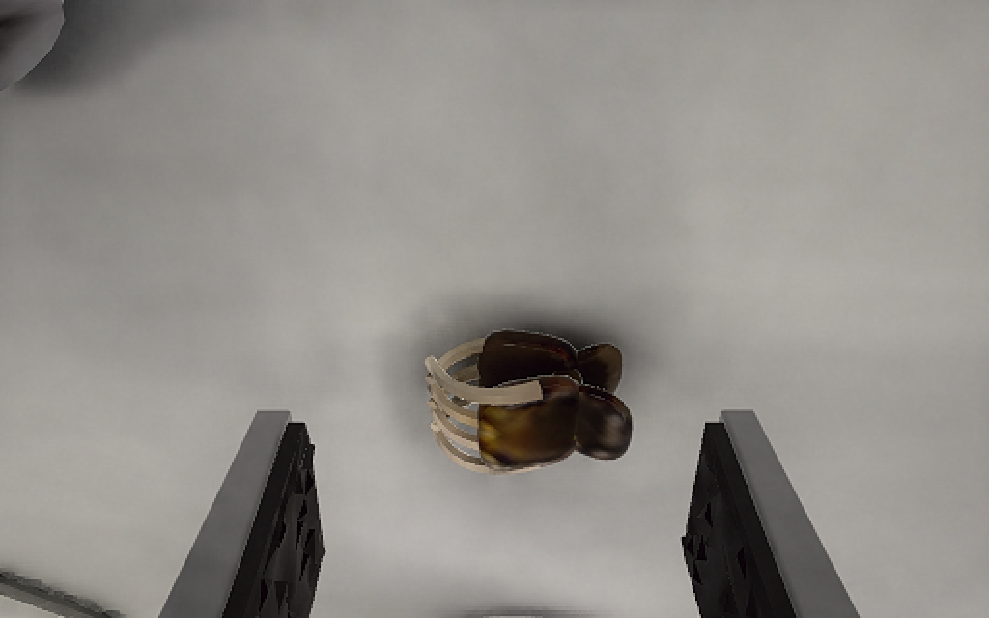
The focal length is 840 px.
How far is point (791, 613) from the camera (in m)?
0.076
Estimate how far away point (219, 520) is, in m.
0.085
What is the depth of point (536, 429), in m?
0.111
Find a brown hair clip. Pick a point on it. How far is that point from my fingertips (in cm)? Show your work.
Where the fingertips would meet: at (504, 487), depth ≈ 10.6 cm
Brown hair clip: at (516, 383), depth ≈ 10.8 cm
Ahead = object depth - fingertip depth = 10.8 - 10.6 = 0.2 cm
Right of the fingertips ≈ 0.2 cm
Down from the fingertips ≈ -1.3 cm
Straight-line distance = √(ahead² + right² + down²) = √(0.2² + 0.2² + (-1.3)²) = 1.3 cm
